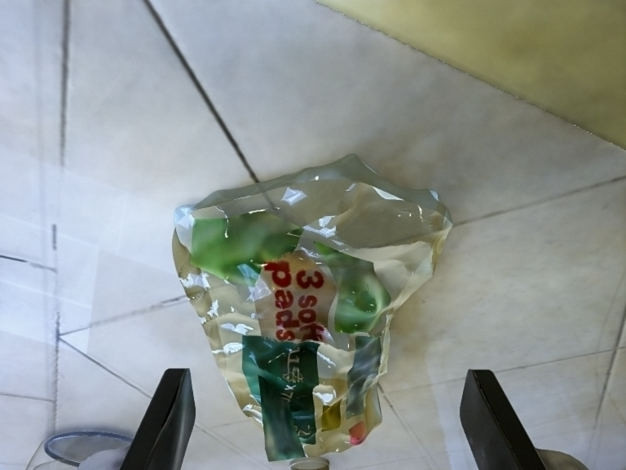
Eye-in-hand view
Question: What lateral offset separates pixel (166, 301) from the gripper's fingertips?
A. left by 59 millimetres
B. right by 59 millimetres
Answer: A. left by 59 millimetres

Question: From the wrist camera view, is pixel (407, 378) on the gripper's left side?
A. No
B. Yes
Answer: A. No

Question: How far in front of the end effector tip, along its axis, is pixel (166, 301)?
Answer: 17 millimetres

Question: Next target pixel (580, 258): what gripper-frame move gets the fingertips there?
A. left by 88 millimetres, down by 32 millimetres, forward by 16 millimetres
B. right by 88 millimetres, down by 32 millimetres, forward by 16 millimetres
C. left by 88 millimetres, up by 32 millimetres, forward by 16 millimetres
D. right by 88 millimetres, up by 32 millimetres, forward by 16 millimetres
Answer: D. right by 88 millimetres, up by 32 millimetres, forward by 16 millimetres

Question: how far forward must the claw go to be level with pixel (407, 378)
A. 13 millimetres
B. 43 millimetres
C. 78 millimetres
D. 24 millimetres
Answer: B. 43 millimetres

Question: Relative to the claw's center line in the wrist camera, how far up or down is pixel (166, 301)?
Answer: up by 14 millimetres

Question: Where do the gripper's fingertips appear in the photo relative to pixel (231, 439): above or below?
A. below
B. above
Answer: B. above

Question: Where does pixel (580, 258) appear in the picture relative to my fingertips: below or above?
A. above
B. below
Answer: A. above

